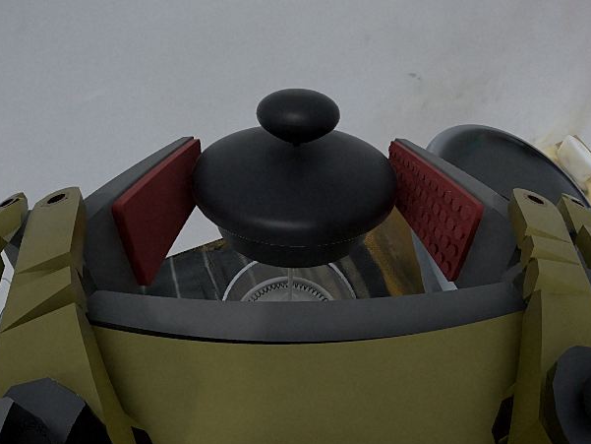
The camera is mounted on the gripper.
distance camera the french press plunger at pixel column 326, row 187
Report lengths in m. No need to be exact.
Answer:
0.07 m.
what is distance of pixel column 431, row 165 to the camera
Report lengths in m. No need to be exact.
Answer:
0.07 m.
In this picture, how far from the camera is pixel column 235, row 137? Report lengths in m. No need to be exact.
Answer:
0.10 m.
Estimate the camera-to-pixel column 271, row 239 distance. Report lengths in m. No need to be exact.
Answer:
0.07 m.
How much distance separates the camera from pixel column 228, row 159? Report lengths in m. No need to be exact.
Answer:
0.08 m.
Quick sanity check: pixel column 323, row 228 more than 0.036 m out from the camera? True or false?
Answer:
True.
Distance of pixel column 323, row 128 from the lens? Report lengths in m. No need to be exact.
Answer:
0.07 m.
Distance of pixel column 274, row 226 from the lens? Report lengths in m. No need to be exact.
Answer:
0.06 m.
